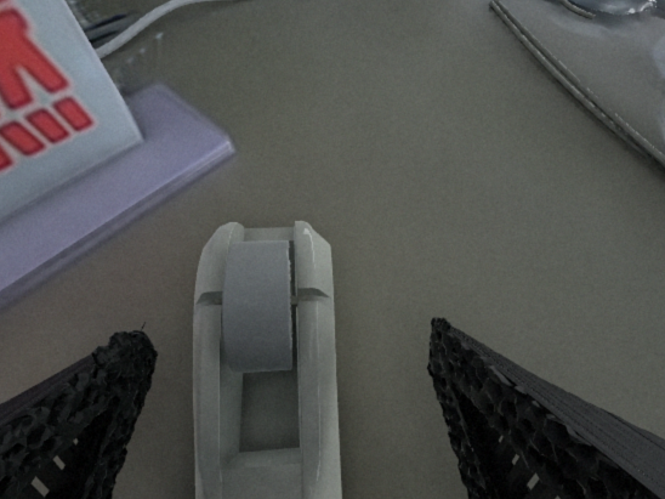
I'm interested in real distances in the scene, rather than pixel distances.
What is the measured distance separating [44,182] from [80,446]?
145 millimetres

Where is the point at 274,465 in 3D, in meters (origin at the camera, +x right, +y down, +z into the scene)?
(-0.018, 0.063, 0.085)

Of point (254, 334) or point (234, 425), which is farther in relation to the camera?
point (234, 425)

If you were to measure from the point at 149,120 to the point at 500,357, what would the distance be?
0.22 metres

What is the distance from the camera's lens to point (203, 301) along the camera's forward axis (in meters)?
0.10

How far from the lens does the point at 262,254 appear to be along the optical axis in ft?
0.28

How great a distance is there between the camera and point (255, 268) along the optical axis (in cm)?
8.2

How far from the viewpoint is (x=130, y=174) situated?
162 millimetres

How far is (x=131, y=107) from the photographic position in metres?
0.18

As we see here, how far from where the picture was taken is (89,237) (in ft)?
0.47

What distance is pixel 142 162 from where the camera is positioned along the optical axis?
0.17 meters

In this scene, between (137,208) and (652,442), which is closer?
(652,442)

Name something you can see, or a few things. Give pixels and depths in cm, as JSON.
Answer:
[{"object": "charging cord", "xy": [540, 60], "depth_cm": 26.0}, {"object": "tape roll", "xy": [265, 345], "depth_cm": 7.9}]

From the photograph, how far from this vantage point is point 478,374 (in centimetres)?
7.1

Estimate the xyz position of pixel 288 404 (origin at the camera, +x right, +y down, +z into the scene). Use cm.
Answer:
(-1.8, 6.1, 11.3)

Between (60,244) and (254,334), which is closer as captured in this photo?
(254,334)

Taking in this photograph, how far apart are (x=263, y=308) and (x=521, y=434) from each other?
0.06 metres

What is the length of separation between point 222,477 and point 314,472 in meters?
0.03
